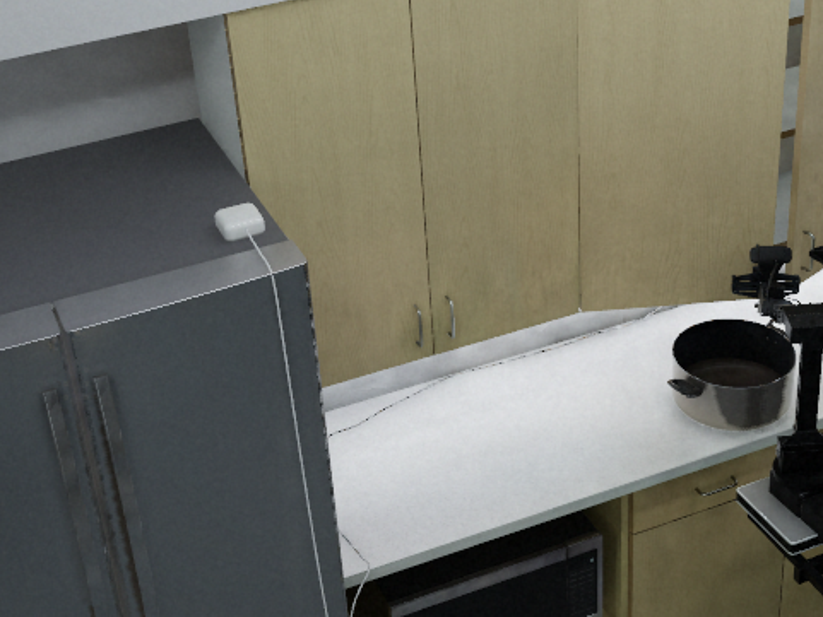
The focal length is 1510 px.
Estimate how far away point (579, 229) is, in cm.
347.2
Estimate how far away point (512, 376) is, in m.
3.929
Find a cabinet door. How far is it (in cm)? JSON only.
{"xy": [512, 246], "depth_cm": 340.6}
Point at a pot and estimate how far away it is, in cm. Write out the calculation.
Pixel: (750, 378)
Opposite edges: (671, 374), (795, 374)
Apparent size = 795 - 671 = 124 px
True size ~ 29.4 cm
Distance = focal length * true size / apparent size = 1510 * 29.4 / 124 = 358.0 cm
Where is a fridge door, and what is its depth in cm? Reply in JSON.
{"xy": [0, 489], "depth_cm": 268.4}
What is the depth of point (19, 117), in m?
3.204
